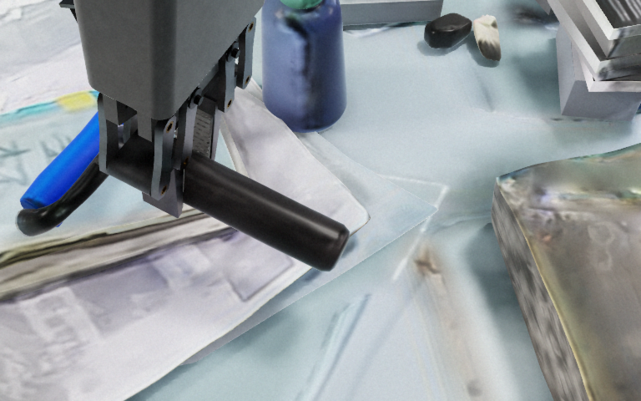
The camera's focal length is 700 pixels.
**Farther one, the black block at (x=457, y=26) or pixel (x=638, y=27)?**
the black block at (x=457, y=26)

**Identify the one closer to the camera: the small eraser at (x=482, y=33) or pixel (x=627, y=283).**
pixel (x=627, y=283)

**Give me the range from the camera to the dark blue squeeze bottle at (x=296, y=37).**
446 millimetres

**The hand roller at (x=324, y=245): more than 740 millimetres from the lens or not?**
nope

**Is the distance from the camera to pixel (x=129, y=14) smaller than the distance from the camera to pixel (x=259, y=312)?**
yep

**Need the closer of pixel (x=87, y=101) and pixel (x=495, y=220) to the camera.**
pixel (x=495, y=220)

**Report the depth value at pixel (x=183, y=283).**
440 millimetres

